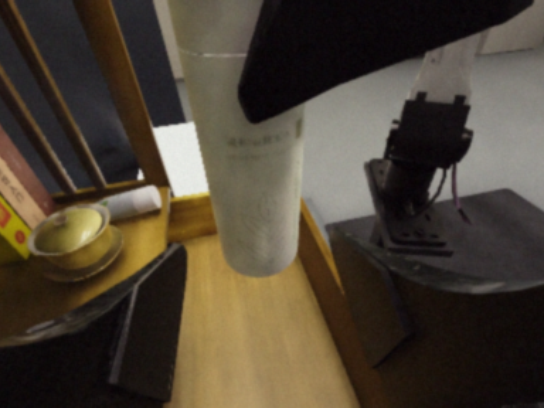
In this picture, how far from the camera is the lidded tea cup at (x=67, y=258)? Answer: about 30.8 centimeters
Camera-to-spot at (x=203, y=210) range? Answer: about 52.6 centimeters
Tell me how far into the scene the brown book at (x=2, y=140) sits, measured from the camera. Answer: about 36.6 centimeters
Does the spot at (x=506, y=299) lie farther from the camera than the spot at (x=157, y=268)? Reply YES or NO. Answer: NO
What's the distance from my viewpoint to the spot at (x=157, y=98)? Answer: about 149.3 centimeters
